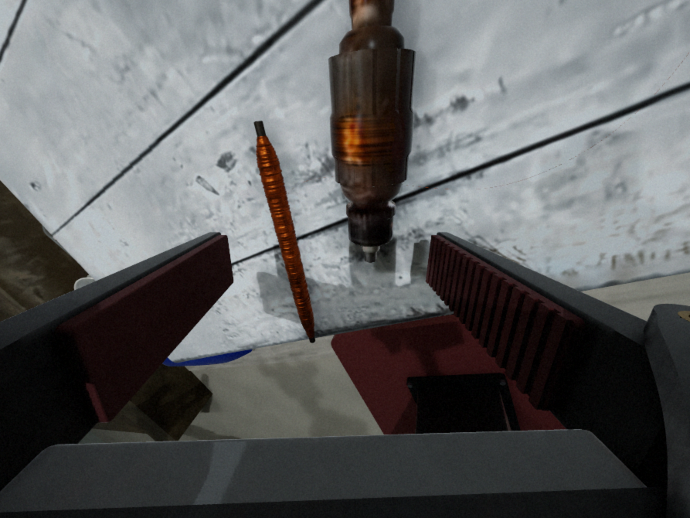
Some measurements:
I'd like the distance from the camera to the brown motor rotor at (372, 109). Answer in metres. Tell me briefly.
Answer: The camera sees the brown motor rotor at (372, 109) at a depth of 0.099 m.
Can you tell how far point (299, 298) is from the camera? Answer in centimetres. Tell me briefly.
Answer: The camera is separated from point (299, 298) by 18.8 cm.
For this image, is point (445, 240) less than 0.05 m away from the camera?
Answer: No.
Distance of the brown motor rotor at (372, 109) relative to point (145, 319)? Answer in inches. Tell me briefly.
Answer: Measured point to point, point (145, 319) and the brown motor rotor at (372, 109) are 3.8 in apart.
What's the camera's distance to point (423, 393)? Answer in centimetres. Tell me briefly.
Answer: The distance from the camera to point (423, 393) is 54.7 cm.
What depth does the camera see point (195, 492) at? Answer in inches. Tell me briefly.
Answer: Point (195, 492) lies at roughly 0.8 in from the camera.
